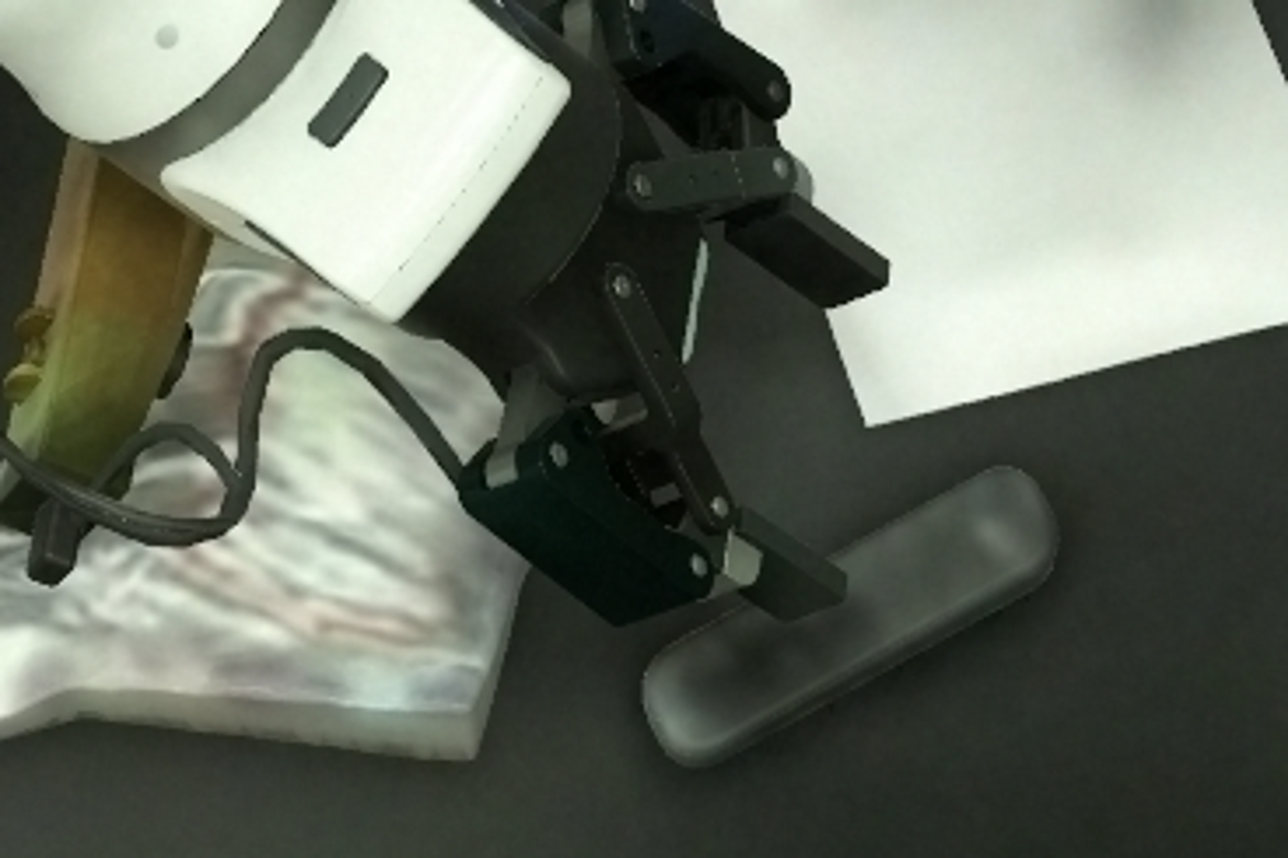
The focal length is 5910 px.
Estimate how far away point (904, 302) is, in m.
1.521
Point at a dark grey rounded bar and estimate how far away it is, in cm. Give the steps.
Position in the image: (796, 667)
Endpoints: (651, 727), (1049, 507)
Size in pixels = √((1049 − 651)² + (727 − 507)²) = 455 px
Actual size ≈ 11.6 cm
Distance = focal length × actual size ÷ size in pixels = 5910 × 11.6 ÷ 455 = 150.7 cm
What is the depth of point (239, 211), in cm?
124.6
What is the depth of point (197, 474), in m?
1.466
